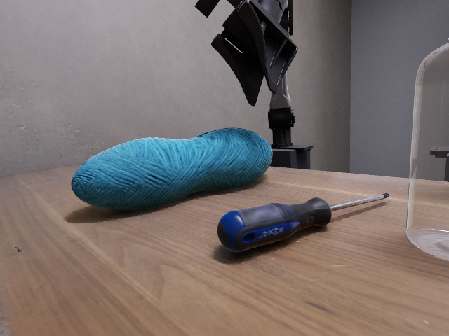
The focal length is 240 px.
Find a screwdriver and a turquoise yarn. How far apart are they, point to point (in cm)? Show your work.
Screwdriver: at (250, 234), depth: about 19.8 cm
Turquoise yarn: at (174, 171), depth: about 32.0 cm
Gap across the image: about 10.0 cm
Depth gap = 32.0 - 19.8 = 12.2 cm
Straight-line distance = sqrt(gap across the image^2 + depth gap^2) = sqrt(10.0^2 + 12.2^2) = 15.8 cm
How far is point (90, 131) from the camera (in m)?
0.867
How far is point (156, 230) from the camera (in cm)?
26.2
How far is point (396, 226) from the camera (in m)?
0.227
